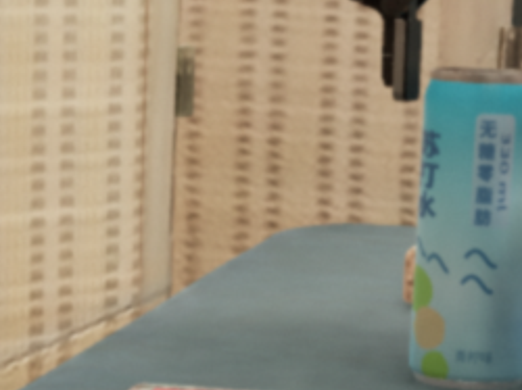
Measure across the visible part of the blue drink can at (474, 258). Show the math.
Real size ≈ 14.8 cm
Opposite edges: (466, 389), (487, 68)
Size in the image = √((487 - 466)² + (389 - 68)²) = 322 px
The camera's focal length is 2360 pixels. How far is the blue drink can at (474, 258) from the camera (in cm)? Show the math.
Distance from the camera = focal length × real size / size in the image = 2360 × 14.8 / 322 = 108.5 cm
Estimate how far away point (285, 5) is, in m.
1.771
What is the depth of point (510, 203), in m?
1.080
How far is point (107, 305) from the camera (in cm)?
141.3
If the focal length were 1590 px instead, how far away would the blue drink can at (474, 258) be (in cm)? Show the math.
Distance from the camera = focal length × real size / size in the image = 1590 × 14.8 / 322 = 73.1 cm
